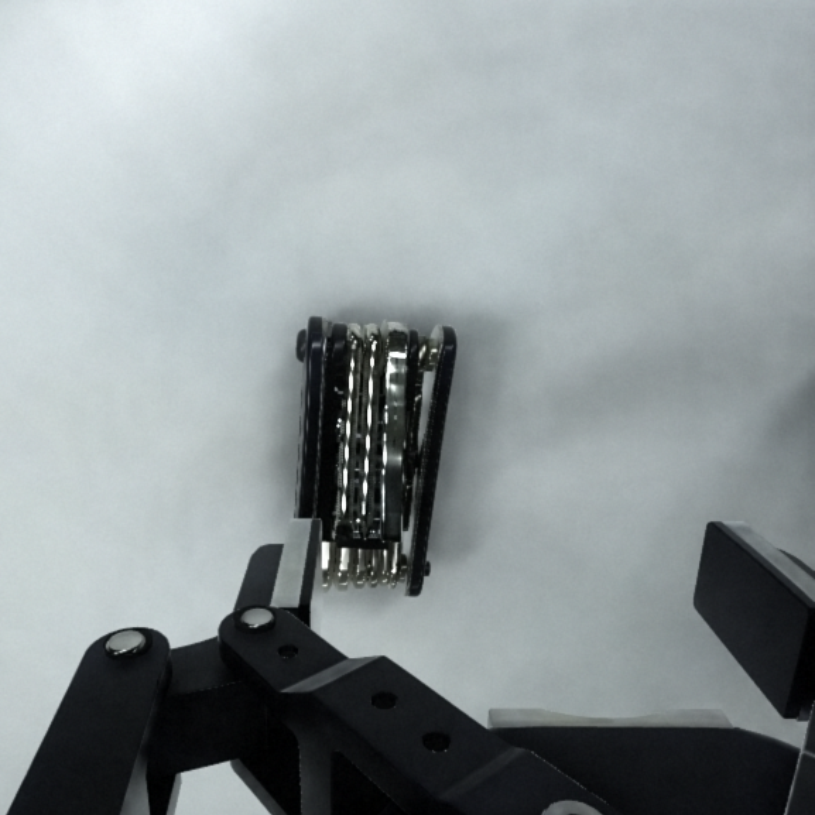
The point at [528, 428] lies roughly 0.080 meters from the fingertips.
The Euclidean distance from the gripper fingertips to the point at [19, 444] is 0.159 meters.
The gripper-frame move from the fingertips to the point at [534, 57] is 0.017 meters to the right, 0.113 meters up and 0.077 meters forward.
